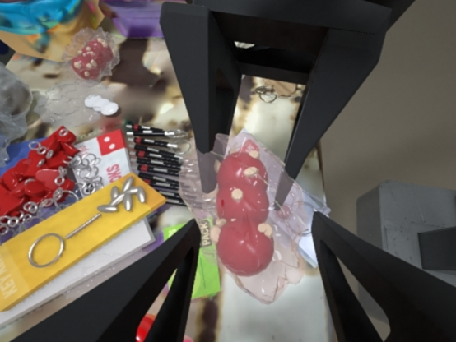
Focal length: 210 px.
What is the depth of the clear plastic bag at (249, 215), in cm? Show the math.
Real size ≈ 7.7 cm
Opposite edges: (217, 134), (280, 294)
Size in the image = sqrt((280 - 217)^2 + (294 - 134)^2) = 172 px
Depth = focal length * real size / size in the image = 210 * 7.7 / 172 = 9.4 cm
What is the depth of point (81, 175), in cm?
24.4
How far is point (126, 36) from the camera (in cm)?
34.4
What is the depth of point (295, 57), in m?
0.11
